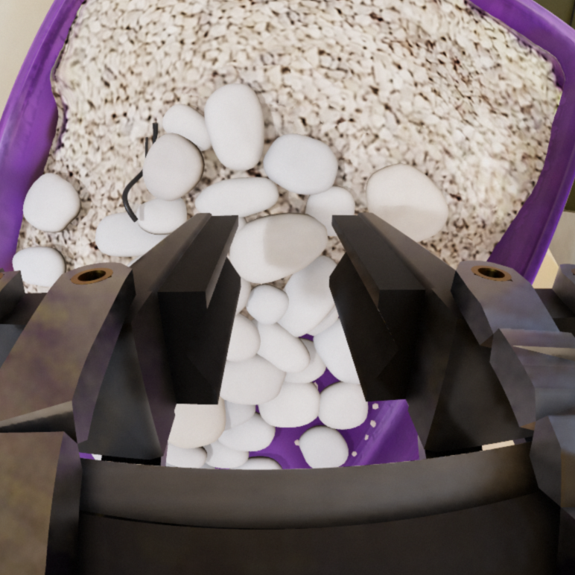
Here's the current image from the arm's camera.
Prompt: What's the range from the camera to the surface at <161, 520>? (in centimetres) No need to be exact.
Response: That's 2 centimetres.

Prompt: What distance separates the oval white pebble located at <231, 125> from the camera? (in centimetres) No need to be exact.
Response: Somewhere near 13 centimetres.

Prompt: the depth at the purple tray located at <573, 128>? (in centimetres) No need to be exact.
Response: It's 12 centimetres away.

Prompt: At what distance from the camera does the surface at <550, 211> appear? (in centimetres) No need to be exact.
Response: 13 centimetres from the camera.

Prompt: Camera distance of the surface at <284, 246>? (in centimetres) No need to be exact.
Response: I'd say 14 centimetres.

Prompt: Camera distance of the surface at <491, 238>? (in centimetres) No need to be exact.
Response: 15 centimetres or so.

